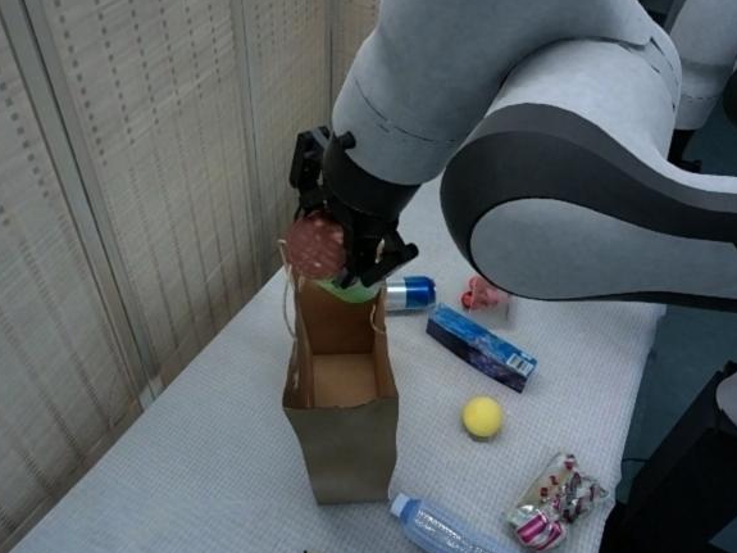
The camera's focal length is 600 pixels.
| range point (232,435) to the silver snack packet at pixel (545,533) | 0.493 m |
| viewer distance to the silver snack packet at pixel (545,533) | 0.818 m |
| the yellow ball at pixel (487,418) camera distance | 0.945 m |
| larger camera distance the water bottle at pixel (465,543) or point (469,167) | The water bottle at pixel (465,543) |
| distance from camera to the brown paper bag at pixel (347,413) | 0.699 m |
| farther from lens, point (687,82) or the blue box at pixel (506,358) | The blue box at pixel (506,358) |
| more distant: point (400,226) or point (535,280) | Point (400,226) |
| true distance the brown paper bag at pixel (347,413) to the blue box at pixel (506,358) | 0.434 m |
